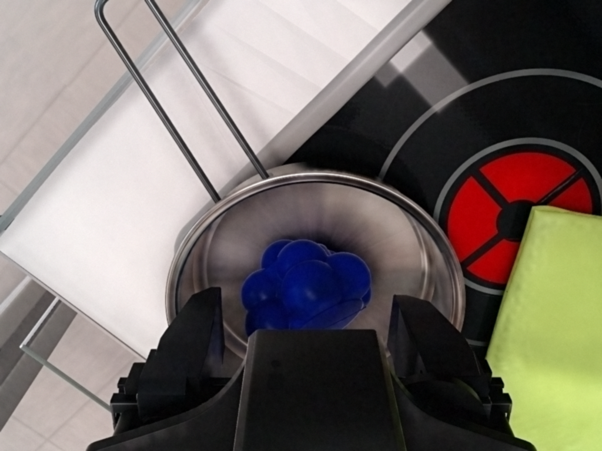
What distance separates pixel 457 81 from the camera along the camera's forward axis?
0.202 m

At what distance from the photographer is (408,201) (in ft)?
0.610

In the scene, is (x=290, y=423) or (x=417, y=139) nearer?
(x=290, y=423)

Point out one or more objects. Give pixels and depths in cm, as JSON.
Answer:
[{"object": "blue bumpy ball", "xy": [287, 277], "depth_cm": 19.0}]

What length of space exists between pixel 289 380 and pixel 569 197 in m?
0.149

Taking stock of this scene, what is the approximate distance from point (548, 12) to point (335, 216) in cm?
9.5

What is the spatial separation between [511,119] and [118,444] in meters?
0.156

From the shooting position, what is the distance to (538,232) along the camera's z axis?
21.2cm

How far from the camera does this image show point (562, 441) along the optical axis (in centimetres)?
24.8

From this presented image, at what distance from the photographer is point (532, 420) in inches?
9.56

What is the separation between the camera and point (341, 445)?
0.096 metres

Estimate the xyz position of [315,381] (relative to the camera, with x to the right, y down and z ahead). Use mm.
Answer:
(3, 28, 110)

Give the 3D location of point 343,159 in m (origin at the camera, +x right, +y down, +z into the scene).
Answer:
(0.015, -0.023, 0.212)

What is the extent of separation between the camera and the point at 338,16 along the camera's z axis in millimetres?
198

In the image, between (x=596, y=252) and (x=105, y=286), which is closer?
(x=596, y=252)

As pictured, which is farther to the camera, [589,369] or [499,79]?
[589,369]

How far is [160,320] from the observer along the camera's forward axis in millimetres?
243

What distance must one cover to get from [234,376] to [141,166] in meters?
0.111
